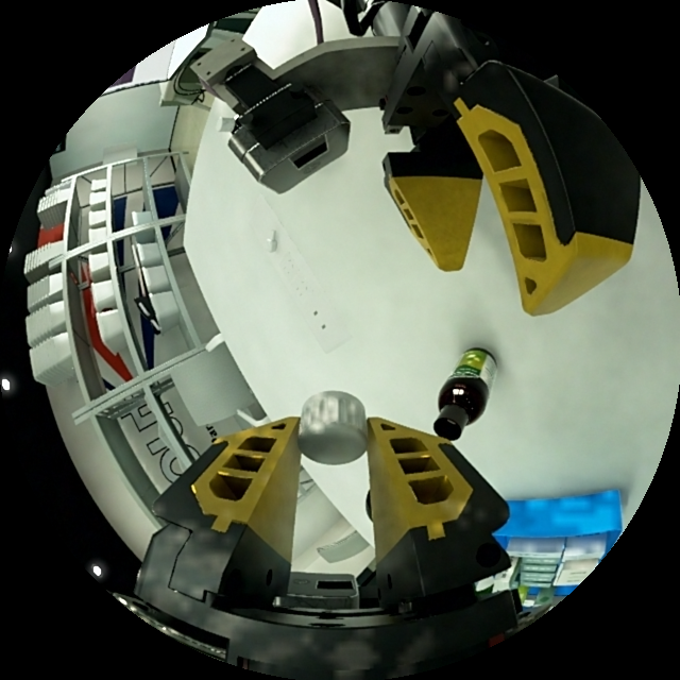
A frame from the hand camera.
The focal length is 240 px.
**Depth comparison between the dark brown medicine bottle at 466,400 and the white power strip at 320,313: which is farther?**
the white power strip

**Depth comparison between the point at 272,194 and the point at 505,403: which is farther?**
the point at 272,194

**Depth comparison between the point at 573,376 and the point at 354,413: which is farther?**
the point at 573,376

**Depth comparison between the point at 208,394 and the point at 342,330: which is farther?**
the point at 208,394

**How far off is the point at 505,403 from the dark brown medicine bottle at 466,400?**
~4.5 inches

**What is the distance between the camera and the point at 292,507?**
~2.9 inches

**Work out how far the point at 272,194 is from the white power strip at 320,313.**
~9.3 inches

